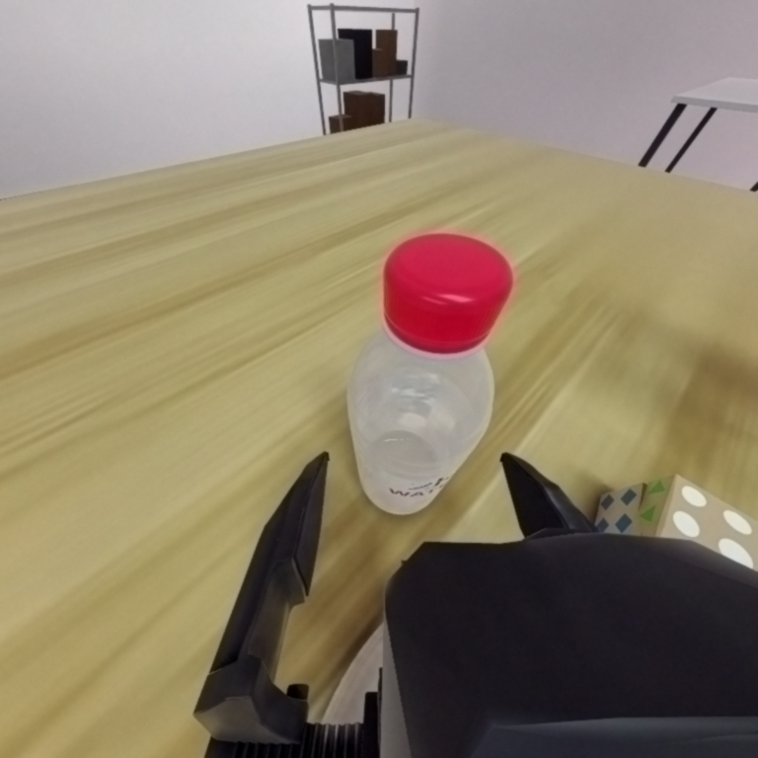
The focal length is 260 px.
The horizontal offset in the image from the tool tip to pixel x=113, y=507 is two hundred three millimetres to the left.
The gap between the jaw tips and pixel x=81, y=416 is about two hundred ninety-one millimetres.
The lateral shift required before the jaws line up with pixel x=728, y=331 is three hundred seventy-seven millimetres to the right.
